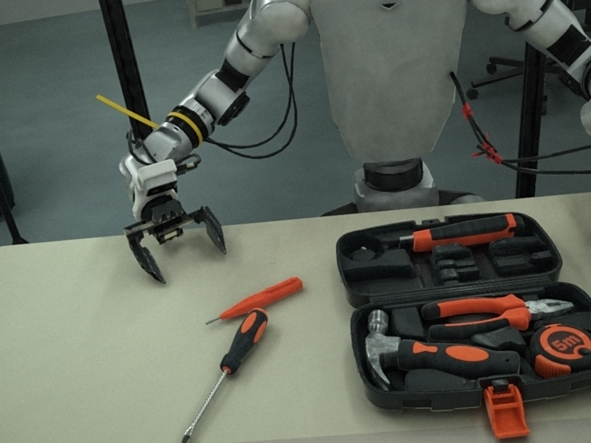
[request] Does the orange voltage tester screwdriver at pixel [272, 296] fall at a range of less than 60 cm from the camera? Yes or no?
[reply] No
[request] Does the spot at pixel [266, 232] fall at a range of less than 160 cm from the camera? Yes or no?
[reply] Yes
[request] Does the spot at pixel [492, 395] fall at a range of less than 35 cm from the camera? Yes or no?
[reply] No
[request] Does the spot at pixel [467, 265] fall at a range of less than 50 cm from the camera? Yes or no?
[reply] No
